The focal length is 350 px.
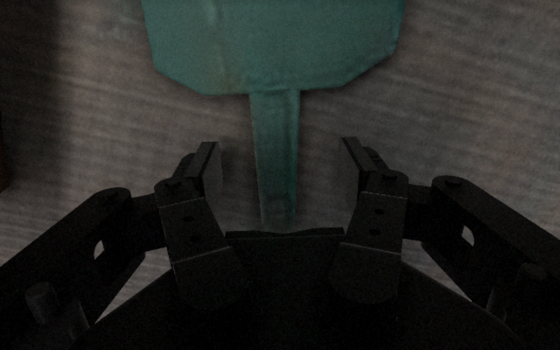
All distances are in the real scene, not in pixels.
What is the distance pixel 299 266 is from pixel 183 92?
0.385 ft

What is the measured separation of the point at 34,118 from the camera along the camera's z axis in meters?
0.170

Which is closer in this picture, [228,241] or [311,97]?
[228,241]

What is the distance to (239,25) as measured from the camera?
14.5cm

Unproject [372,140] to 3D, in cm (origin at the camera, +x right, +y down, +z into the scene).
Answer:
(4.7, -1.8, 18.0)

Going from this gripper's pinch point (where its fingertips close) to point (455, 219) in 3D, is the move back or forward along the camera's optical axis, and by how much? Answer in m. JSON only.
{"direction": "back", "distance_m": 0.048}

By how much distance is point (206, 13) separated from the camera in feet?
0.468

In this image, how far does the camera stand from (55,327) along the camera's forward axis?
0.073m

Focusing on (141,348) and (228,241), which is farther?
(228,241)

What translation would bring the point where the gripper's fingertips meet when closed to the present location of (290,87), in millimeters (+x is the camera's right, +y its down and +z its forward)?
(5, -34, 1)

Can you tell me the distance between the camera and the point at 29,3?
0.485 ft

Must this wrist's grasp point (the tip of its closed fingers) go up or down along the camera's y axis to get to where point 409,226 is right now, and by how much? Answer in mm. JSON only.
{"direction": "down", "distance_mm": 22}

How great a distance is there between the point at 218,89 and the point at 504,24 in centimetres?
13.1

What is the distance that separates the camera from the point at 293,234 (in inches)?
3.58

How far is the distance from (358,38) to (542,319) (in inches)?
4.65

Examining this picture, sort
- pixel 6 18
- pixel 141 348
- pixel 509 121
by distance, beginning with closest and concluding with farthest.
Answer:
pixel 141 348, pixel 6 18, pixel 509 121

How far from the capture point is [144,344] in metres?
0.062

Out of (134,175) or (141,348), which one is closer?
(141,348)

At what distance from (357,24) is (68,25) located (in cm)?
12.4

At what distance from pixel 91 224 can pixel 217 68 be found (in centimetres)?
8.6

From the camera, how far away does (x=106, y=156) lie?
17.9 cm

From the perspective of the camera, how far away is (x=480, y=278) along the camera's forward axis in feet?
0.305

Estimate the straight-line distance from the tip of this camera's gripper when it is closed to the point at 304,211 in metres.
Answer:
0.051

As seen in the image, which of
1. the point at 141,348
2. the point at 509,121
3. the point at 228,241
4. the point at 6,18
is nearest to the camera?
the point at 141,348

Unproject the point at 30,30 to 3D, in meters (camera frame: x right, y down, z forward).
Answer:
(-0.108, -0.063, 0.152)

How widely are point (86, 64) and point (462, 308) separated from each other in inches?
6.73

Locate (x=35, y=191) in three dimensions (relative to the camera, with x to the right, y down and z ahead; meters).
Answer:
(-0.130, 0.009, 0.187)
